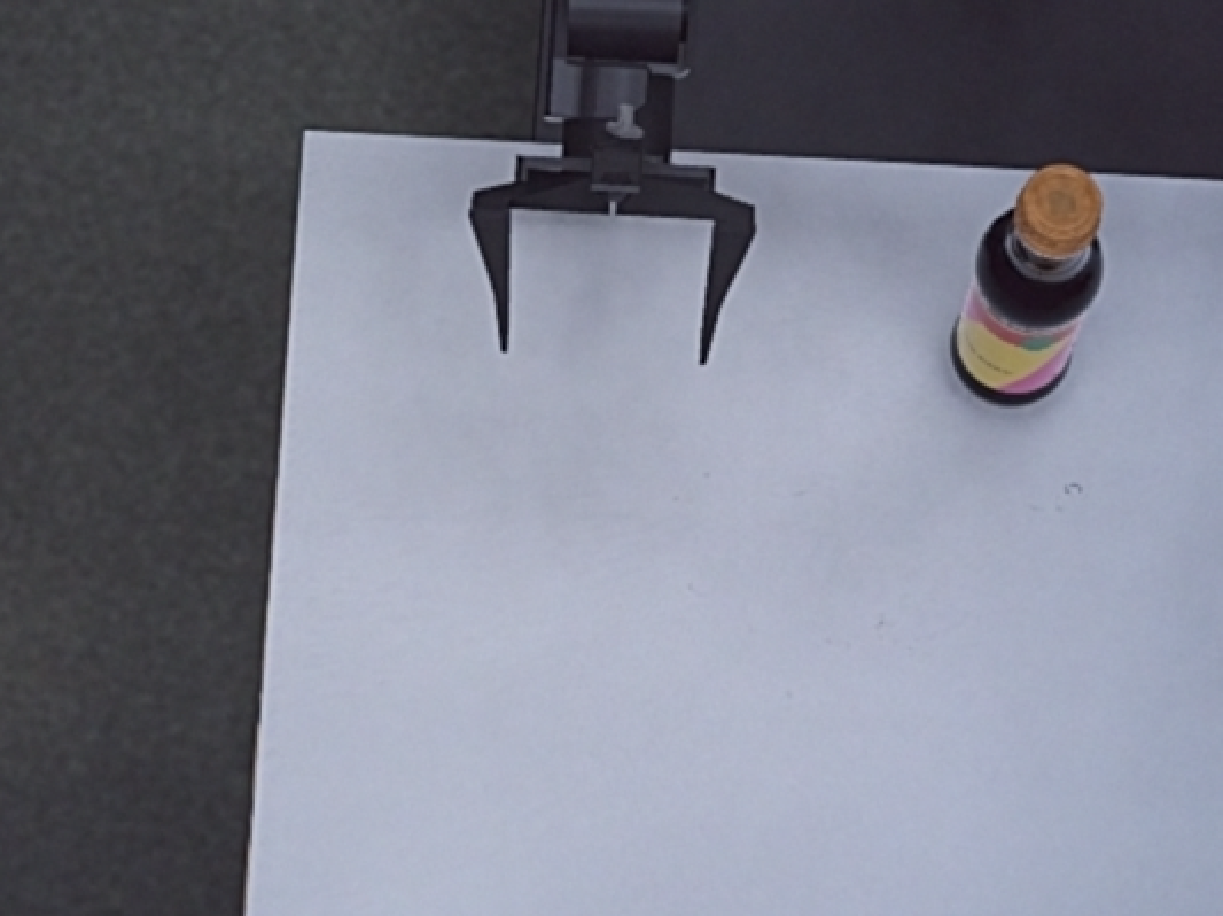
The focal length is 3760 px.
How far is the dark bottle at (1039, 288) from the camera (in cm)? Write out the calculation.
Real span ≈ 6.1 cm
Endpoints: (975, 267), (1089, 305)
Span in pixels = √((1089 − 975)² + (305 − 267)²) = 120 px
Distance from the camera = focal length × real span / span in pixels = 3760 × 6.1 / 120 = 191.1 cm
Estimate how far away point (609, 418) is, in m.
2.056
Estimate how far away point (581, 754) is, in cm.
200.0
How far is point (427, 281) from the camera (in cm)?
208.2
